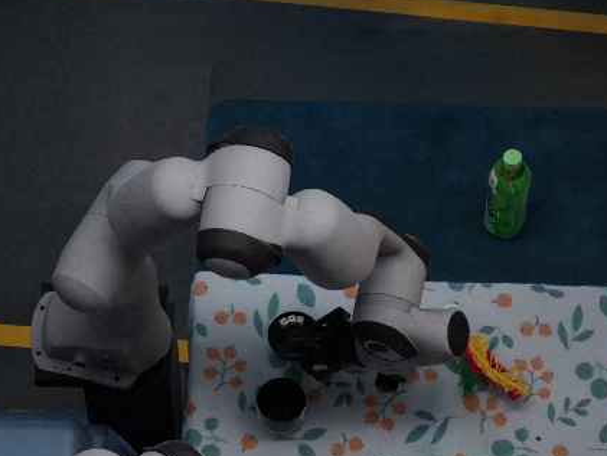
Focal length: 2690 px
Camera-to-surface at column 310, row 209 range? Tell me briefly. Answer: It's roughly 3.70 metres from the lens.
Is it the green drink bottle near column 506, row 204 or the surface at column 257, row 260 that's farther from the camera? Use a full sentence. Answer: It would be the green drink bottle near column 506, row 204.
What depth would a depth sensor at the camera report for the black round container near column 289, row 410? Tell me briefly. Answer: Depth: 4.24 metres.
From where this photo was taken, how far away is the colourful feather toy near column 477, row 357? Tell me briefly. Answer: Somewhere near 4.24 metres.
what depth is the surface at column 92, row 349 at
Tell me briefly. Answer: Maybe 4.19 metres.
Depth to the surface at column 541, row 439, please. Tell me briefly. Answer: Around 4.22 metres.
In this picture, how far from the camera is the surface at column 594, row 207? Tell me briefly. Answer: It's roughly 4.42 metres from the lens.
What is the depth value of the surface at column 515, row 202? Use a full sentence. Answer: The camera is 4.27 metres from the surface at column 515, row 202.
